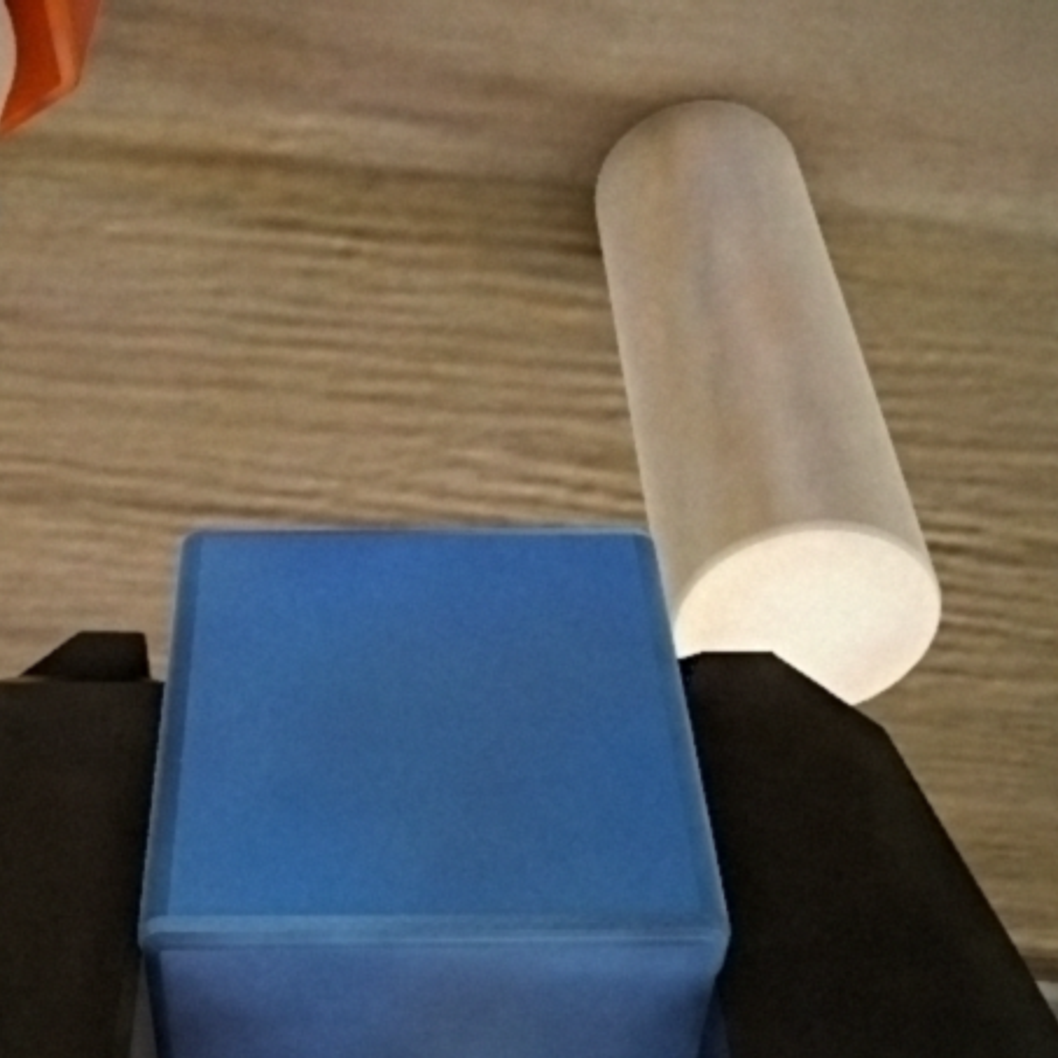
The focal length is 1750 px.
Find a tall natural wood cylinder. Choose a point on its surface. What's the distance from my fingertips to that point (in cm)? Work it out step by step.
Where the fingertips would meet: at (415, 767), depth ≈ 11.1 cm
Tall natural wood cylinder: at (746, 526), depth ≈ 18.4 cm
Ahead = object depth − fingertip depth = 18.4 − 11.1 = 7.3 cm
Right of the fingertips ≈ 3.7 cm
Down from the fingertips ≈ -1.7 cm
Distance = √(ahead² + right² + down²) = √(7.3² + 3.7² + (-1.7)²) = 8.4 cm
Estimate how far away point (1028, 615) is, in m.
0.312
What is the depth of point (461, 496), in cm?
29.5
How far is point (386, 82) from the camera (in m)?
0.245
